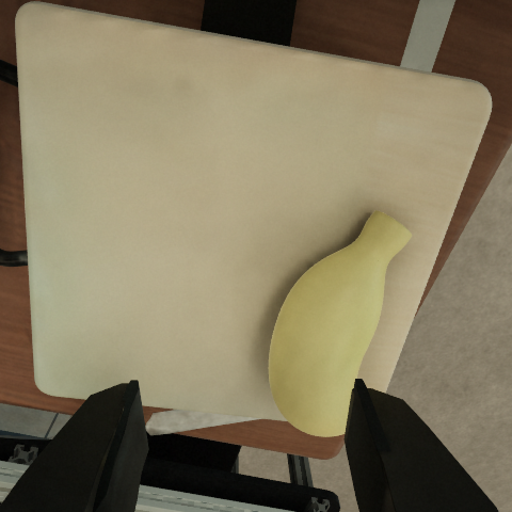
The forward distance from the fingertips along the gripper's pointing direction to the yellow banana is 0.027 m.
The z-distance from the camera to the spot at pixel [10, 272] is 0.272 m.
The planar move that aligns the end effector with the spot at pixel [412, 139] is 0.053 m to the right and 0.055 m up.
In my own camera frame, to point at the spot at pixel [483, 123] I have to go up.
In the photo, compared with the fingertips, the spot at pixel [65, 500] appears lower.
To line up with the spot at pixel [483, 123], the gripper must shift right.
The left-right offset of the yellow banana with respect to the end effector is 0.023 m to the right.
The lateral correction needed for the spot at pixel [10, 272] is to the left.
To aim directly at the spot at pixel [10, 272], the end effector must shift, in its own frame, down.
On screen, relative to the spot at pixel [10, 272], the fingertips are lower.
